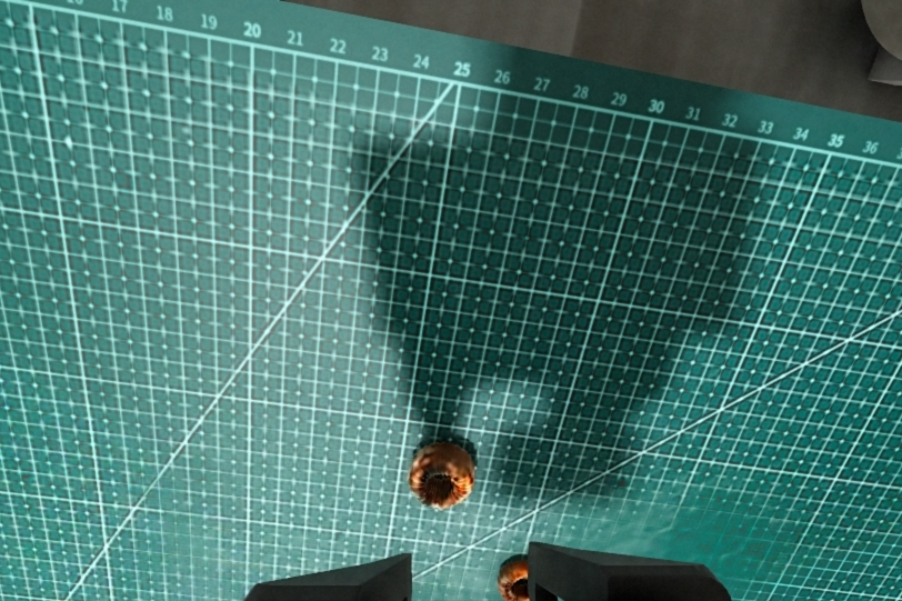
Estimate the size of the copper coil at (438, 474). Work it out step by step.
Real size ≈ 2.1 cm
Opposite edges: (408, 468), (474, 483)
Apparent size = √((474 - 408)² + (483 - 468)²) = 68 px
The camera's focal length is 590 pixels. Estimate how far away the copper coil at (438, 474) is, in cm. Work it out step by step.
Depth = focal length · real size / apparent size = 590 · 2.1 / 68 = 18.2 cm
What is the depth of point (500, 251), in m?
0.164
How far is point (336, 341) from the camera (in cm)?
17.5
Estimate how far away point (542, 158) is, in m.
0.152
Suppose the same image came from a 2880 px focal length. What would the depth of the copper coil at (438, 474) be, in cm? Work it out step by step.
Depth = focal length · real size / apparent size = 2880 · 2.1 / 68 = 88.9 cm
